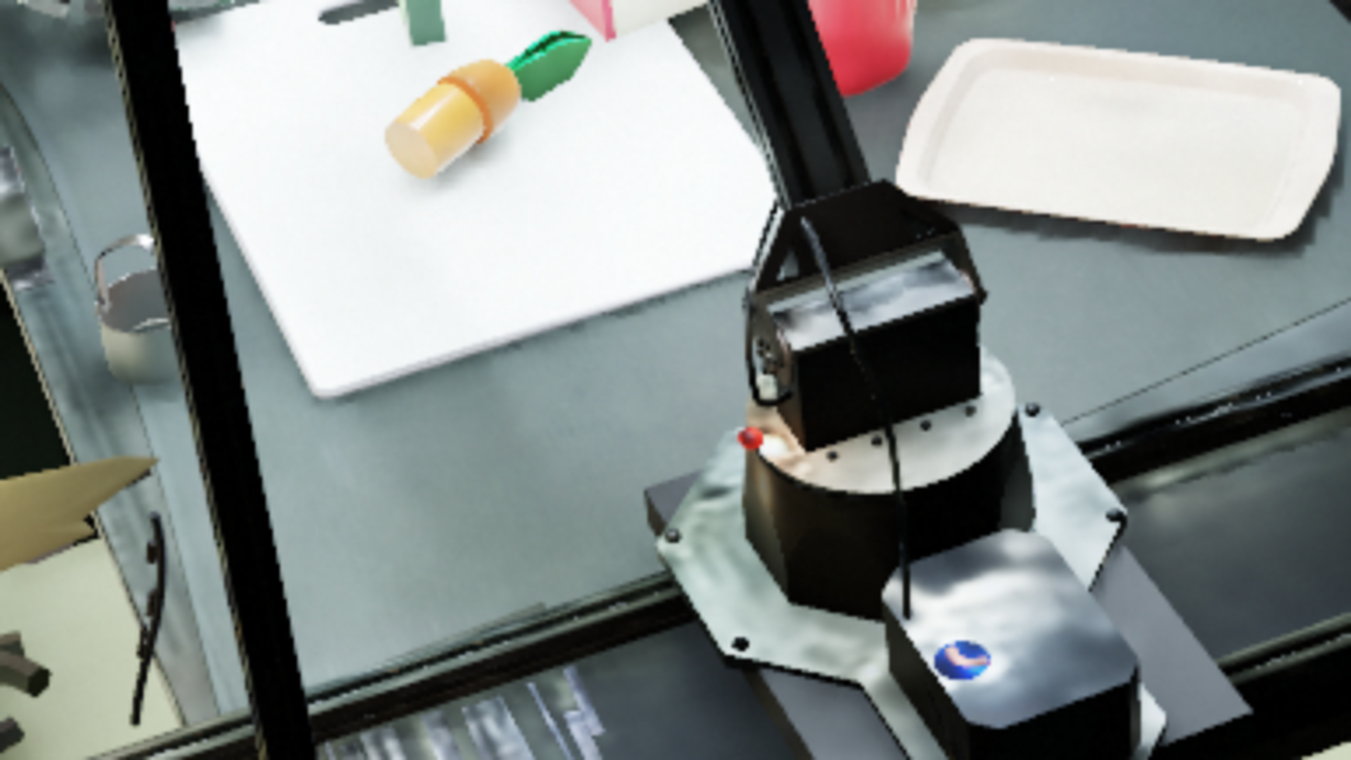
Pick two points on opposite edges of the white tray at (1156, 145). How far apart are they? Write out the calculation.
True span ≈ 23.1 cm
Edge pixels: (913, 114), (1332, 163)
Apparent span = √((1332 − 913)² + (163 − 114)²) = 422 px
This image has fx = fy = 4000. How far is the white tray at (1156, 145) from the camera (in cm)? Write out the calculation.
Depth = focal length × true span / apparent span = 4000 × 23.1 / 422 = 219.0 cm
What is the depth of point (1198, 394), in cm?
200.8
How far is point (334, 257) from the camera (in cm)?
212.2
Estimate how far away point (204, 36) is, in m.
2.294
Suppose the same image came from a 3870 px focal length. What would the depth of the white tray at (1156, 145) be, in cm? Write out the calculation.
Depth = focal length × true span / apparent span = 3870 × 23.1 / 422 = 211.8 cm
